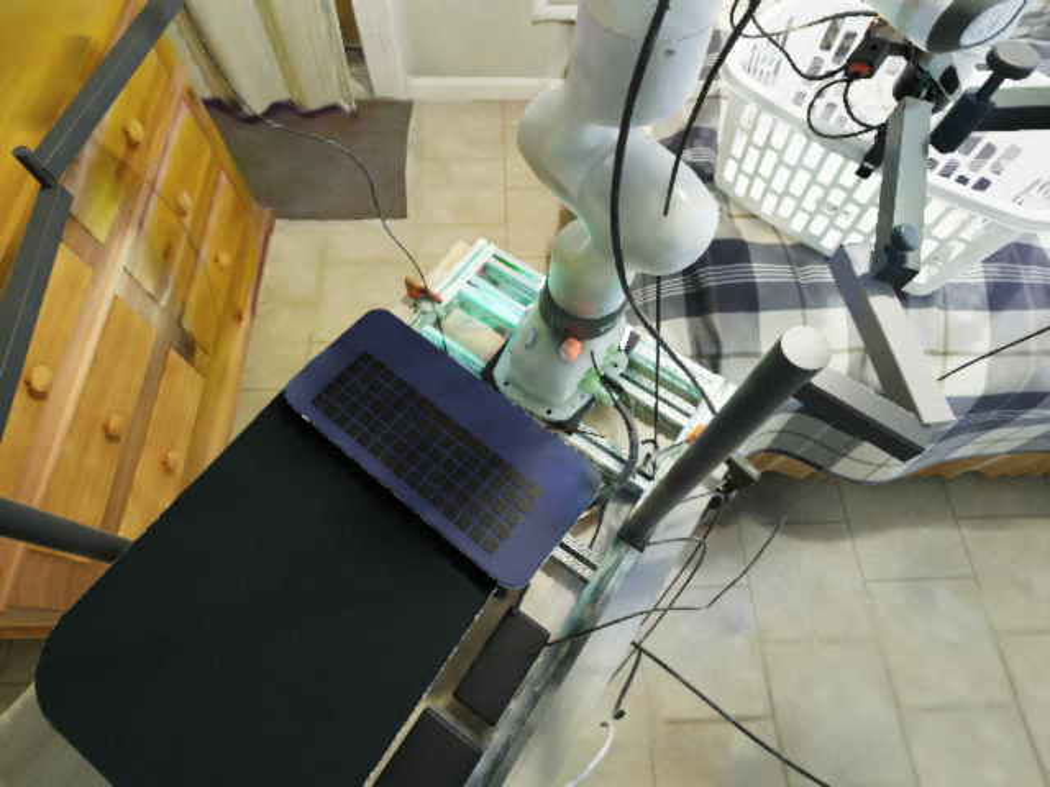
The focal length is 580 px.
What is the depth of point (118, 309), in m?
1.176
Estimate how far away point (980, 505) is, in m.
1.638
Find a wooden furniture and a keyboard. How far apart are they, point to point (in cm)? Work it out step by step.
Wooden furniture: pixel (158, 446), depth ≈ 131.1 cm
Keyboard: pixel (530, 499), depth ≈ 65.0 cm
Difference in the image plane ≈ 83.7 cm
Depth difference = 131.1 − 65.0 = 66.1 cm
Distance = √(difference in the image plane² + depth difference²) = √(83.7² + 66.1²) = 106.7 cm
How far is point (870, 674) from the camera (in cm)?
144.4
